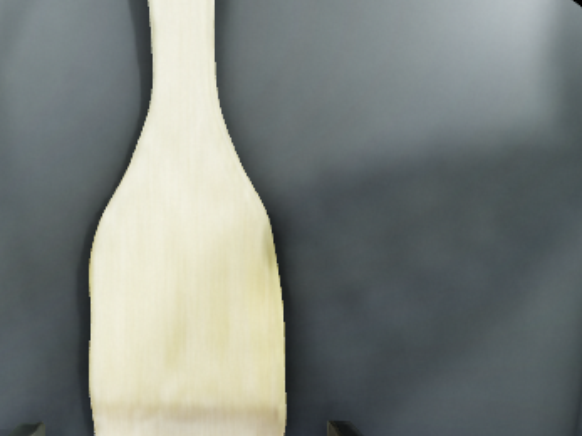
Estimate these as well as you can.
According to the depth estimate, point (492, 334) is one hundred eighty-nine millimetres from the camera.
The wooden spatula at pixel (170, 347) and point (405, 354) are seventy-four millimetres apart.
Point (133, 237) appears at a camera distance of one hundred fifty-nine millimetres.
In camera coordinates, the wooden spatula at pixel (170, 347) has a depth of one hundred sixty-two millimetres.
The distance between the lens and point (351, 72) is one hundred seventy-seven millimetres.
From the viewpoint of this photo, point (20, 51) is one hundred fifty-seven millimetres away.
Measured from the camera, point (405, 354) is one hundred eighty-four millimetres away.
